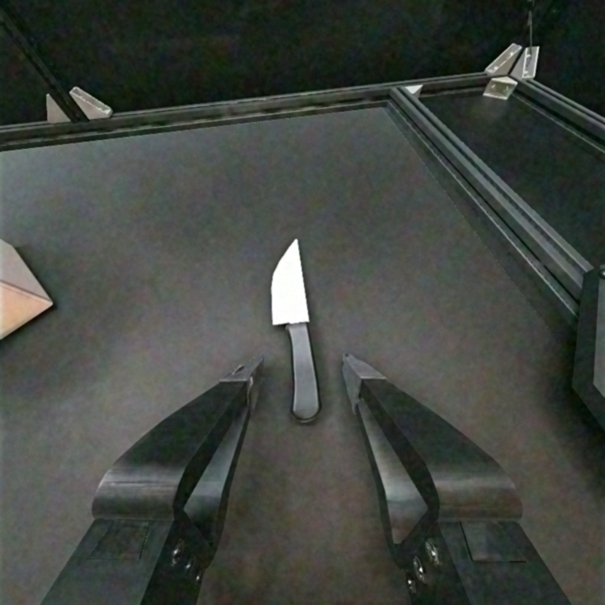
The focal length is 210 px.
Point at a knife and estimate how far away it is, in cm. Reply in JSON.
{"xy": [310, 406], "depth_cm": 11.0}
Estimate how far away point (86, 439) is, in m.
0.117
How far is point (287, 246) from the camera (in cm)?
18.0
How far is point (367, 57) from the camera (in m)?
0.272
